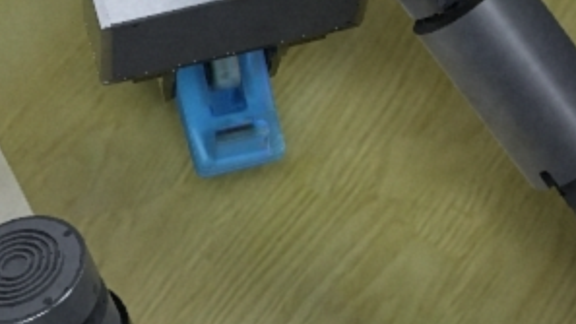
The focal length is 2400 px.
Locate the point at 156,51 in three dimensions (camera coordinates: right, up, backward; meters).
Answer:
(-0.071, 0.060, -1.301)

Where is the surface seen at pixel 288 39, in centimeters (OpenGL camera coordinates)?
(0.0, 6.8, -133.9)

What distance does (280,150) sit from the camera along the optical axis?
1.407 metres

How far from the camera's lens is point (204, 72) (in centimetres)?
141.0

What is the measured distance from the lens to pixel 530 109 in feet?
3.849

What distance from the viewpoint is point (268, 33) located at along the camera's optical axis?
1.322 meters

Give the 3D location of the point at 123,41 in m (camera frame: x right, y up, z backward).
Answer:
(-0.088, 0.064, -1.274)

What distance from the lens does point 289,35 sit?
4.377 feet

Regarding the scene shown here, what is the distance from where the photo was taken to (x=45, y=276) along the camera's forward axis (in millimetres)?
907

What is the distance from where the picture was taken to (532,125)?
1177 mm

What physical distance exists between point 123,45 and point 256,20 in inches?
2.95

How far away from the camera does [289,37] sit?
1.337m

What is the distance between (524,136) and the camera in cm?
118.2
